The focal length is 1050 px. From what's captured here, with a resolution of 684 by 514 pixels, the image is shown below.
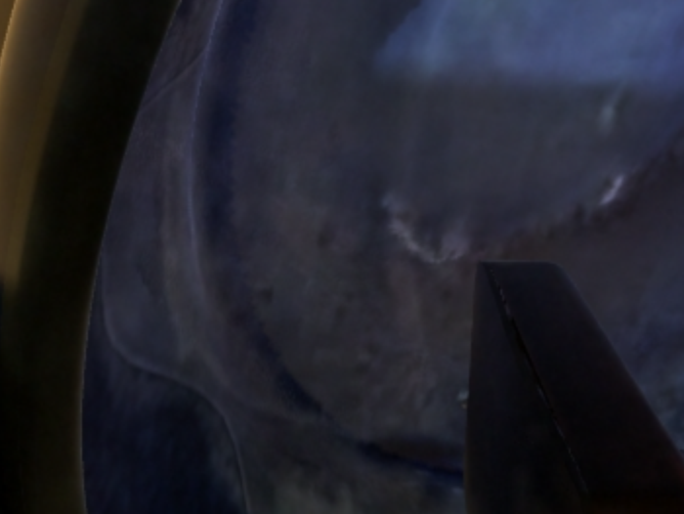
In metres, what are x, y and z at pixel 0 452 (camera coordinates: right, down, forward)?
(-0.024, 0.014, 0.072)

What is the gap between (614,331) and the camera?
6.90 inches

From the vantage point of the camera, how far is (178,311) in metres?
0.109

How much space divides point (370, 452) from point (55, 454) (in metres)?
0.091

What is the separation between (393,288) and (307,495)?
0.033m

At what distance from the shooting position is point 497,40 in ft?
0.454

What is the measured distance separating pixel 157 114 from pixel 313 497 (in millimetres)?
66

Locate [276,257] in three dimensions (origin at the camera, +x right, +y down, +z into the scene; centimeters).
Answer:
(-0.8, 0.0, 13.7)

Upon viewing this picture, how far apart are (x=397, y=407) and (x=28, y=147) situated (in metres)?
0.106

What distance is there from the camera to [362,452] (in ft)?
0.507

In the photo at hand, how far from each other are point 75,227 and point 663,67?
113mm

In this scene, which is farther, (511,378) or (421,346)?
(421,346)

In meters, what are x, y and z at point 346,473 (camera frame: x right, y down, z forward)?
(0.001, 0.031, 0.149)

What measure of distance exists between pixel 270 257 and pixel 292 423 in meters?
0.024

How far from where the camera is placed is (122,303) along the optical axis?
9.6cm

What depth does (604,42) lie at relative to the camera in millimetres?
146

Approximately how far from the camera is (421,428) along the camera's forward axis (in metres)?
0.163

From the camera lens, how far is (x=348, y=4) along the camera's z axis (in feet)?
0.408

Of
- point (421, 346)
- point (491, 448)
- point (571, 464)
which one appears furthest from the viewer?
point (421, 346)

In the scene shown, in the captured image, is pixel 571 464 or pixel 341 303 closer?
pixel 571 464

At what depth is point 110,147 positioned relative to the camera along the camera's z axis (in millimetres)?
60

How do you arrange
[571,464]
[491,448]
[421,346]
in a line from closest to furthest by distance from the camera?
[571,464] < [491,448] < [421,346]
